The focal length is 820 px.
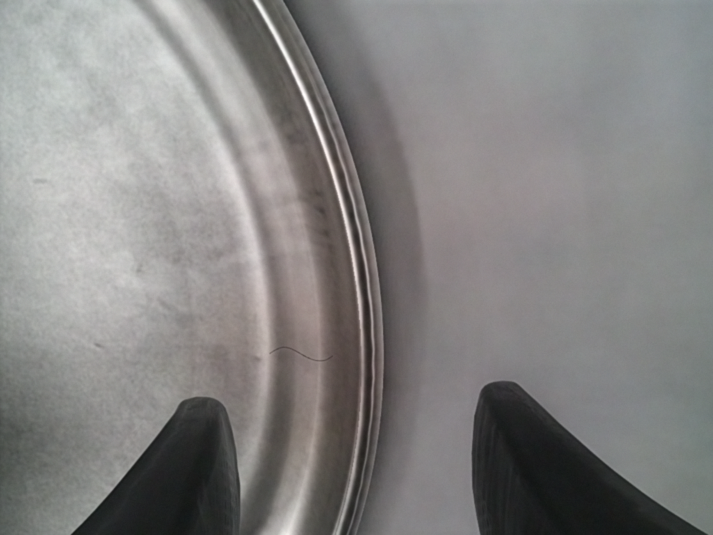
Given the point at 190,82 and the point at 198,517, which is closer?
the point at 198,517

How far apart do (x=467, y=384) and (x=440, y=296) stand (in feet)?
0.066

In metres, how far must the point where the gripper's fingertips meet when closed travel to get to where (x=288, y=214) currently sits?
0.059

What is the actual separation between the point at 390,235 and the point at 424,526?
0.067 metres

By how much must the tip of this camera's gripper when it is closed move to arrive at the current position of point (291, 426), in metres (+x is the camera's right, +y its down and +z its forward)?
(-0.014, 0.008, 0.055)

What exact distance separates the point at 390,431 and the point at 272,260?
0.046 m

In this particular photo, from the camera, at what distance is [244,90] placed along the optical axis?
159 mm

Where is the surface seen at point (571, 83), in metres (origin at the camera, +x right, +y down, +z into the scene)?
(0.042, -0.036, 0.159)

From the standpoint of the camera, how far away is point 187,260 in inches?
6.77

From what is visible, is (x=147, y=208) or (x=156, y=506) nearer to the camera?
(x=156, y=506)

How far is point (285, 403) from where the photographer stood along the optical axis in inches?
6.90

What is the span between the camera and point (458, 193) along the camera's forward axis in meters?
0.166

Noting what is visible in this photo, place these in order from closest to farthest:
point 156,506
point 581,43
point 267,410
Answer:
point 156,506
point 581,43
point 267,410

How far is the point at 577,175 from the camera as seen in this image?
163mm

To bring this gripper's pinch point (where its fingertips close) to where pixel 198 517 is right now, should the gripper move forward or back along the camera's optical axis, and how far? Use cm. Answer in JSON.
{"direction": "back", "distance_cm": 3.3}

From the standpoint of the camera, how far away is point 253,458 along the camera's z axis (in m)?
0.180

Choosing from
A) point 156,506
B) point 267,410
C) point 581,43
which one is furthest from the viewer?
point 267,410

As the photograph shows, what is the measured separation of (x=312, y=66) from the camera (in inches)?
5.72

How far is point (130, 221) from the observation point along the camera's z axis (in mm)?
171

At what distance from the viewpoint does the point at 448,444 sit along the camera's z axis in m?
0.178

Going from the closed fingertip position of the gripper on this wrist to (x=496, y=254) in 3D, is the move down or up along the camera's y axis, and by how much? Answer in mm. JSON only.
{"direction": "up", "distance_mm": 29}

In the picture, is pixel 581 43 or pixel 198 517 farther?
pixel 581 43

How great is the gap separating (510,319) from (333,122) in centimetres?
5.7

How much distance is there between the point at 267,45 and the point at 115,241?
5.5cm

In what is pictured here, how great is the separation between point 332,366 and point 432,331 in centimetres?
2.3

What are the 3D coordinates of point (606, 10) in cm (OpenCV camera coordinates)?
(4.7, -4.9, 15.5)

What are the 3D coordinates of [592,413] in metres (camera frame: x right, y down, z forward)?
(0.050, 0.031, 0.173)
